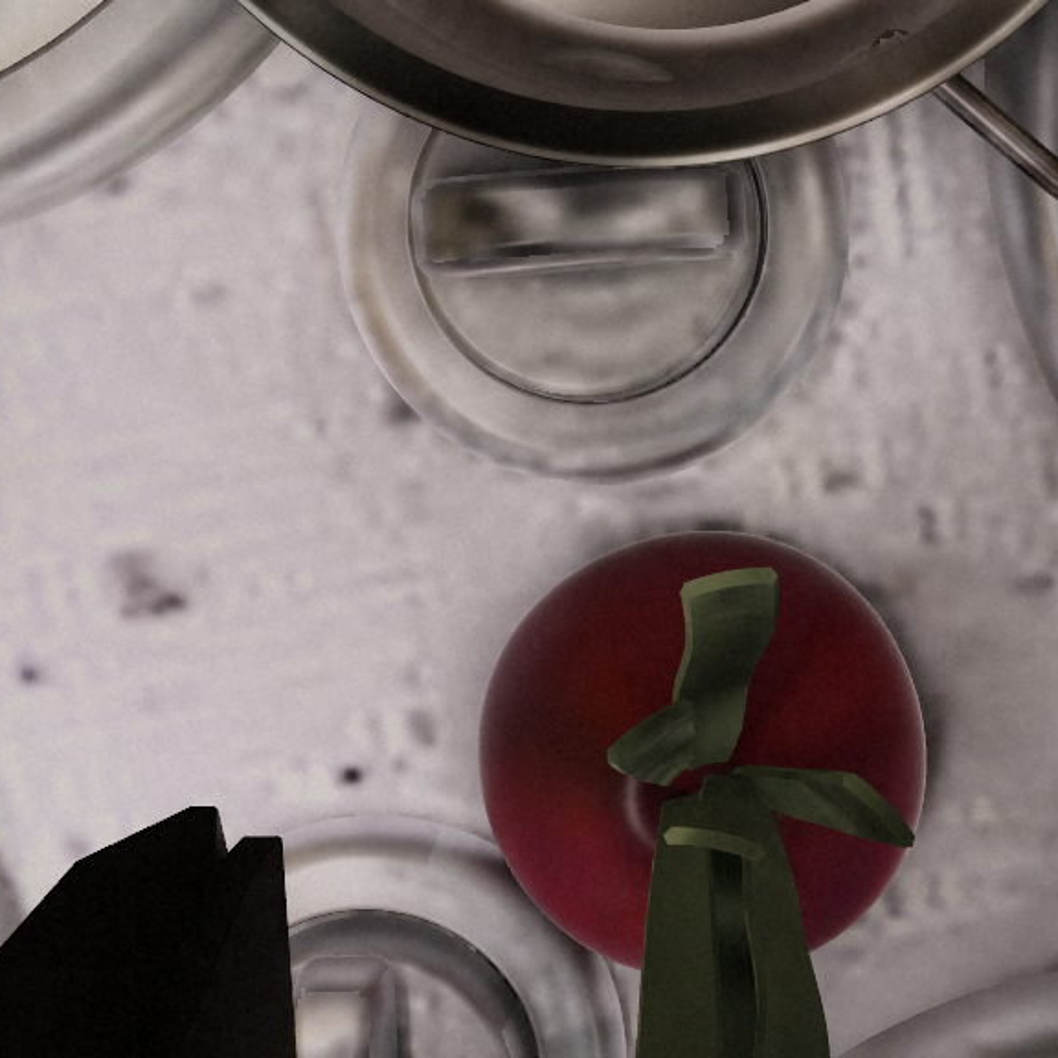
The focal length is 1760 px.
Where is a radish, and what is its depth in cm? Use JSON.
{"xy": [752, 715], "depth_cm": 17.5}
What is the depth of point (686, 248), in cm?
17.2
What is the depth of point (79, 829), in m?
0.196
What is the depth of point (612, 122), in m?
0.154
